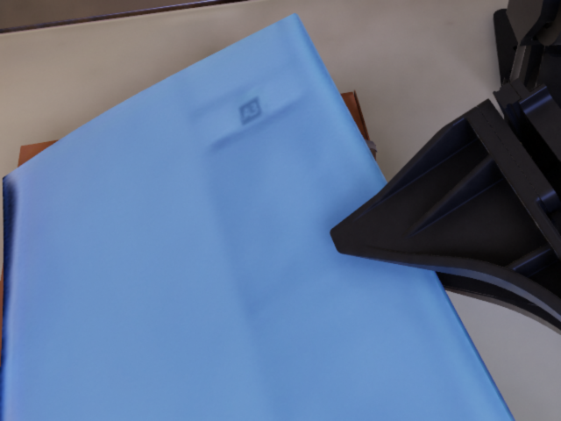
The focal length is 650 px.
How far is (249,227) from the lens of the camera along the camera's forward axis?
0.318 meters

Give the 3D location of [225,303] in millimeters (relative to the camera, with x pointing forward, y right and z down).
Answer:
(299, -25, 43)

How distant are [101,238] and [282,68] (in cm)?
13.4

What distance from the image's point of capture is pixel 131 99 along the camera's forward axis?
0.388 metres

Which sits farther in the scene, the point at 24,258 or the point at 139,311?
the point at 24,258

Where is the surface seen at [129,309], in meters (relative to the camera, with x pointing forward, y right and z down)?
(0.316, -0.073, 0.048)

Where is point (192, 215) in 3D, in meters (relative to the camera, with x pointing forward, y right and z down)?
(0.333, -0.045, 0.002)

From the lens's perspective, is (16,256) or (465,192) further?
(16,256)

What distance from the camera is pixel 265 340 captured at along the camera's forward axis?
0.282 metres

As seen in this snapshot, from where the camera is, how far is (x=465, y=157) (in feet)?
0.854

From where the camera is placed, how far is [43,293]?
1.106ft

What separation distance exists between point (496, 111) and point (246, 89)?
0.519 feet

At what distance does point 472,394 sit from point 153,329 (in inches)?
5.72

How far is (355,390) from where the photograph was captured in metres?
0.257

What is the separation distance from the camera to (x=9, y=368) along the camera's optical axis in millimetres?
316

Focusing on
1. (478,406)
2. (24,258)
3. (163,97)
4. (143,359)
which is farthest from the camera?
(163,97)

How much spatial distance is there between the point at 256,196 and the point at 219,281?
0.154 ft

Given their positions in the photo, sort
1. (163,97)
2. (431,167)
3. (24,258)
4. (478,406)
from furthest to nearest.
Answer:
1. (163,97)
2. (24,258)
3. (431,167)
4. (478,406)

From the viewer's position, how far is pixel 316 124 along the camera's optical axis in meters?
0.334

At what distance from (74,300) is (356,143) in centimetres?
16.1

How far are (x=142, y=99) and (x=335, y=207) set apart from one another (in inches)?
5.79

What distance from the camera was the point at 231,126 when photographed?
354mm

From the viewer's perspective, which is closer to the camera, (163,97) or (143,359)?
(143,359)
